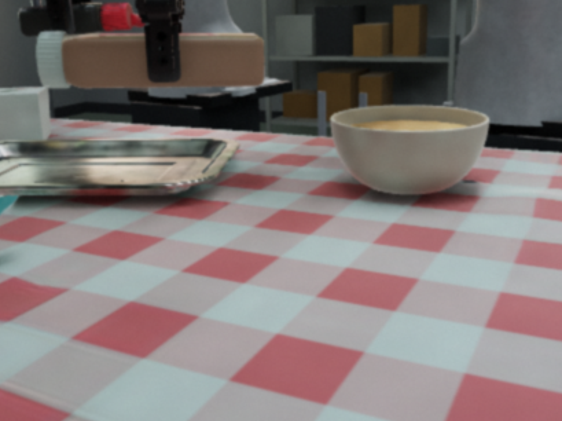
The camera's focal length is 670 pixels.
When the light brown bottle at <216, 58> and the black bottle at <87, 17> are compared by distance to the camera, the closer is the light brown bottle.
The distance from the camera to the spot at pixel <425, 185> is 0.467 metres.
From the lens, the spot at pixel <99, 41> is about 0.444 metres away.
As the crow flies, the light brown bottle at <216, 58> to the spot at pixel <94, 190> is 0.137 metres.
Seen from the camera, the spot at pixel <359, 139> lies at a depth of 0.461 metres.
